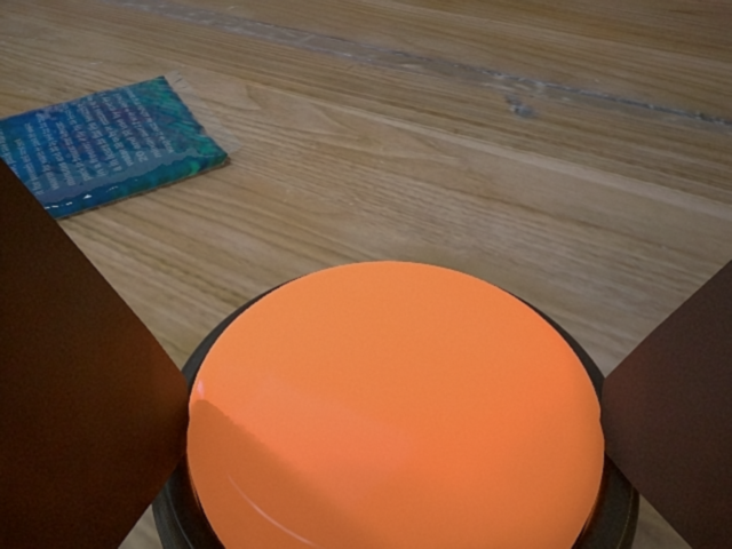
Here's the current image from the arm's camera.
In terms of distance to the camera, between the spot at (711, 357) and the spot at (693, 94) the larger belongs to the spot at (693, 94).
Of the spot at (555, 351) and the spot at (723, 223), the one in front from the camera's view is the spot at (555, 351).
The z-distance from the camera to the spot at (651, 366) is eight centimetres.
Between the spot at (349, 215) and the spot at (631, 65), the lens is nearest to the spot at (349, 215).
